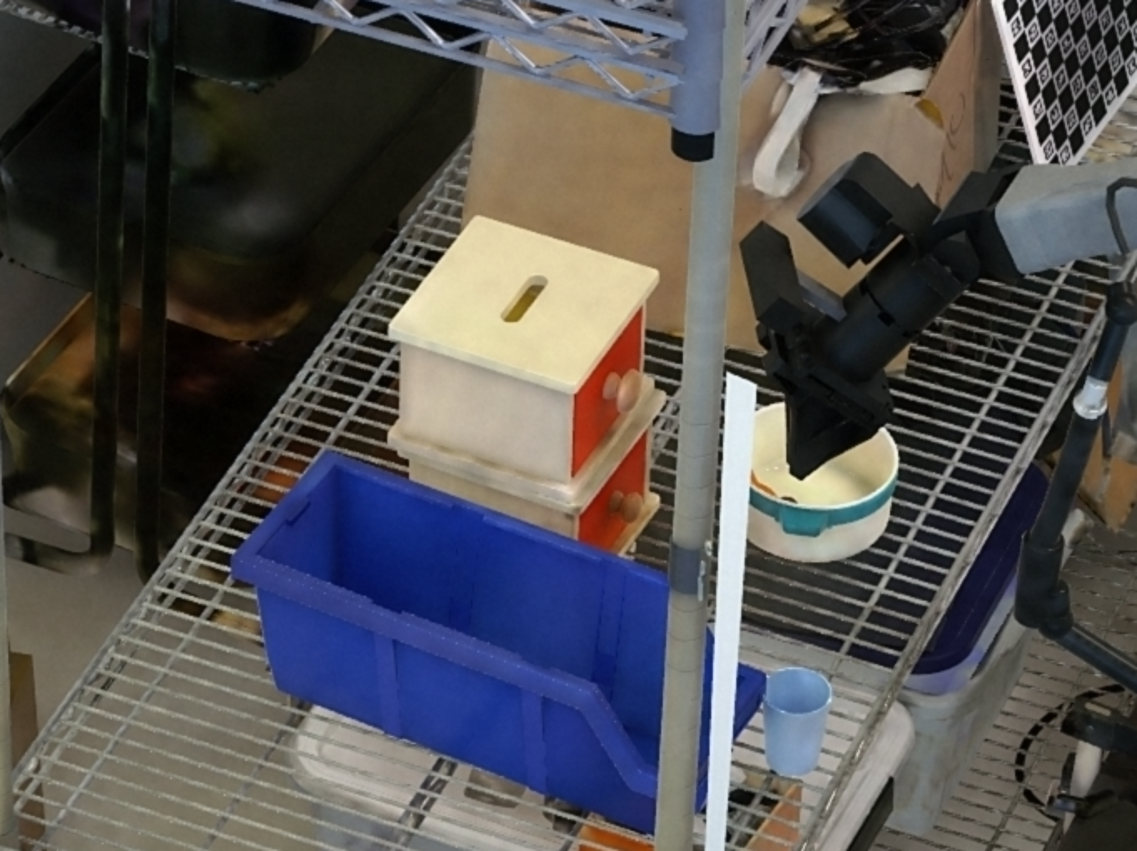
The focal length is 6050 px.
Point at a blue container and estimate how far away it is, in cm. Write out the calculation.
Location: (459, 596)
Opposite edges: (423, 745), (510, 515)
Apparent size = √((510 − 423)² + (745 − 515)²) = 246 px
Physical size ≈ 17.5 cm
Distance = focal length × physical size / apparent size = 6050 × 17.5 / 246 = 430.4 cm
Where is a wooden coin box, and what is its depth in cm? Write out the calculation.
Location: (555, 392)
Opposite edges: (394, 317), (647, 397)
Apparent size = √((647 − 394)² + (397 − 317)²) = 265 px
Physical size ≈ 19.4 cm
Distance = focal length × physical size / apparent size = 6050 × 19.4 / 265 = 442.9 cm
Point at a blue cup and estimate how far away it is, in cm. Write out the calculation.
Location: (805, 710)
Opposite edges: (797, 667), (797, 775)
Apparent size = 775 − 667 = 108 px
Physical size ≈ 7.7 cm
Distance = focal length × physical size / apparent size = 6050 × 7.7 / 108 = 431.3 cm
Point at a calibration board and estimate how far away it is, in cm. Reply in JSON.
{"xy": [1106, 32], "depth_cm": 482.1}
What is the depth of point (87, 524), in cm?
542.0
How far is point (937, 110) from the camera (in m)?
4.58
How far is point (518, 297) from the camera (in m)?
4.37
